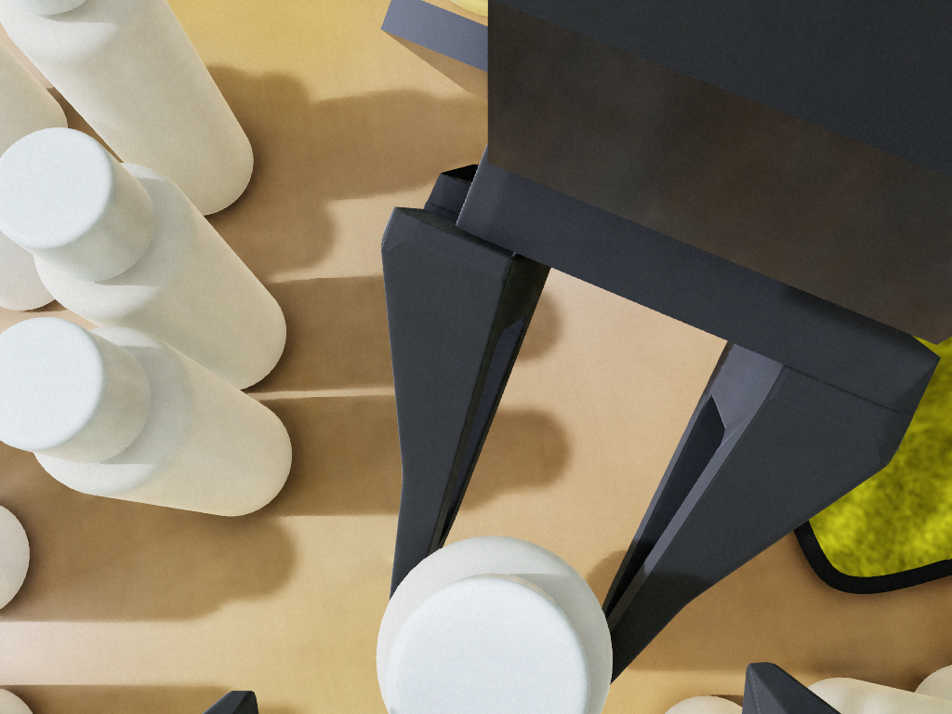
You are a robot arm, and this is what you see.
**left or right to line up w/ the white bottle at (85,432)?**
left

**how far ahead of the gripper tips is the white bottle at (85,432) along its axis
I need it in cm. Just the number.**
7.2

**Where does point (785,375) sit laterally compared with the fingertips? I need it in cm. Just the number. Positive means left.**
-4.0

